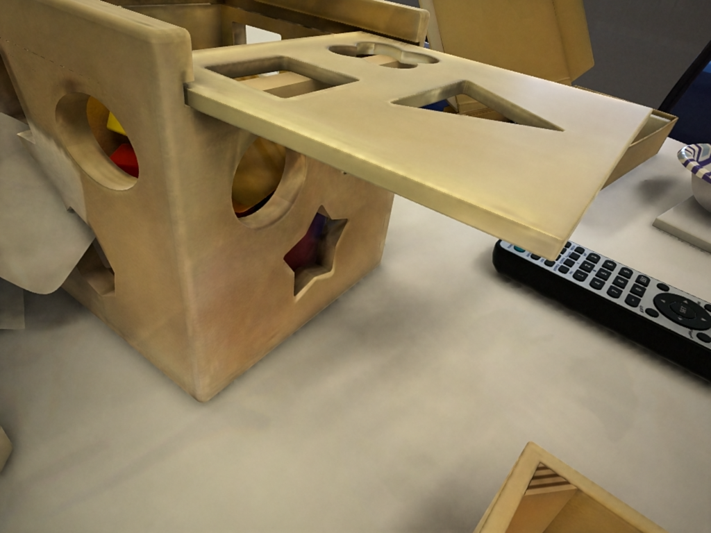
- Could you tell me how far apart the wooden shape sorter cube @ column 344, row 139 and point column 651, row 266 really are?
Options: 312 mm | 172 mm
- 312 mm
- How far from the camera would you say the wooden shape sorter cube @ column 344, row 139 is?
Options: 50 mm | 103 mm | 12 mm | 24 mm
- 103 mm
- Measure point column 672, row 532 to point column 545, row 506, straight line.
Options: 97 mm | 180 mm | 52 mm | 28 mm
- 97 mm
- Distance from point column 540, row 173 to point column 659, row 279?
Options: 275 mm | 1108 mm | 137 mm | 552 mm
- 275 mm
